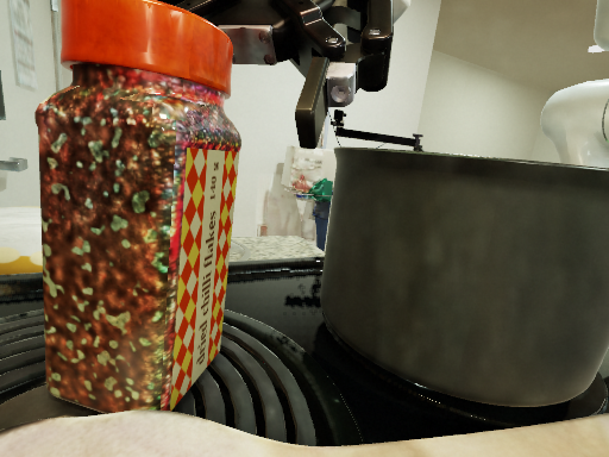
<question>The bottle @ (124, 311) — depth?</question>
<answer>11.0 cm</answer>
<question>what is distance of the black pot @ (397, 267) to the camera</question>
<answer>15.0 cm</answer>
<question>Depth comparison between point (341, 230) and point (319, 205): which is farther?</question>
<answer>point (319, 205)</answer>
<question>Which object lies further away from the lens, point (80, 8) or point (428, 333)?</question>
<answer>point (428, 333)</answer>
